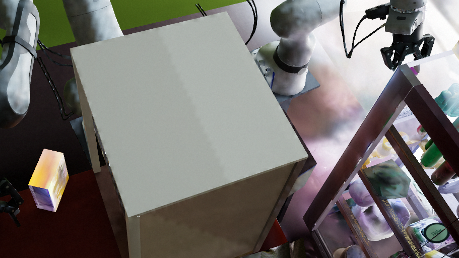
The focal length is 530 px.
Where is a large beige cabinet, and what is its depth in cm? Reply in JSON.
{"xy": [212, 148], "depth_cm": 78.3}
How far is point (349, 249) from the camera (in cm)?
182.8
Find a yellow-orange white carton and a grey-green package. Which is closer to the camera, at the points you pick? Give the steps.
Yellow-orange white carton: at (56, 176), depth ≈ 113.1 cm
Grey-green package: at (386, 182), depth ≈ 155.4 cm
Compare the depths: 113.1 < 155.4
Answer: yellow-orange white carton
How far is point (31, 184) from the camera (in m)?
1.092
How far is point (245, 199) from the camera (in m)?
0.853
